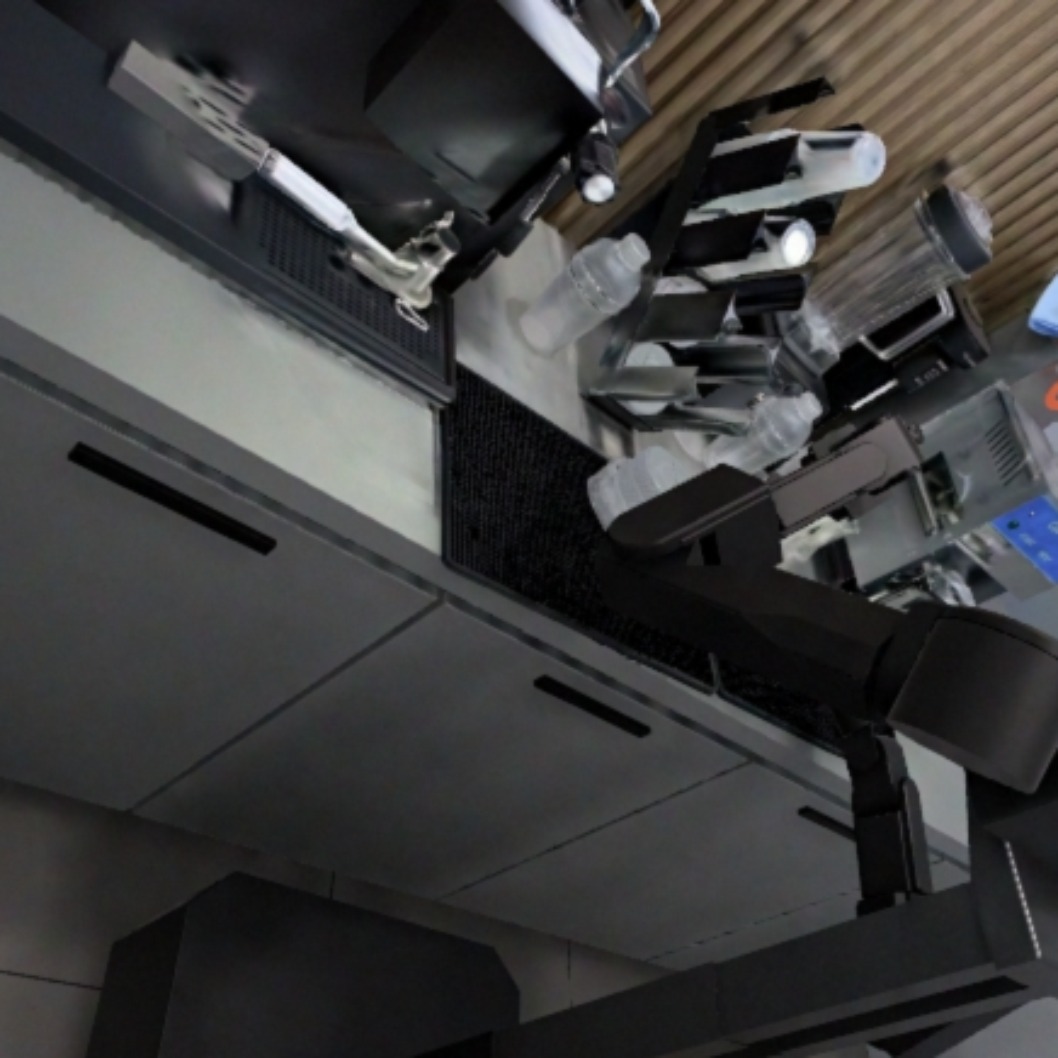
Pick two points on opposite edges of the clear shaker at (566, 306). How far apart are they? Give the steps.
Actual size: about 16.9 cm
Edges: (525, 337), (625, 262)
Apparent size = sqrt((625 - 525)^2 + (337 - 262)^2) = 125 px
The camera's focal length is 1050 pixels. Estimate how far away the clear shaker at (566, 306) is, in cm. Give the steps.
Distance from the camera = focal length * actual size / apparent size = 1050 * 16.9 / 125 = 142.0 cm
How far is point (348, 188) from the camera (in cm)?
110.6
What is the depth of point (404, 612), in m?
1.161
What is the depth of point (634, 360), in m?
1.415
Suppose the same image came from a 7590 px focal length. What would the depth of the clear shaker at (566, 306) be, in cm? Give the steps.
Distance from the camera = focal length * actual size / apparent size = 7590 * 16.9 / 125 = 1026.2 cm
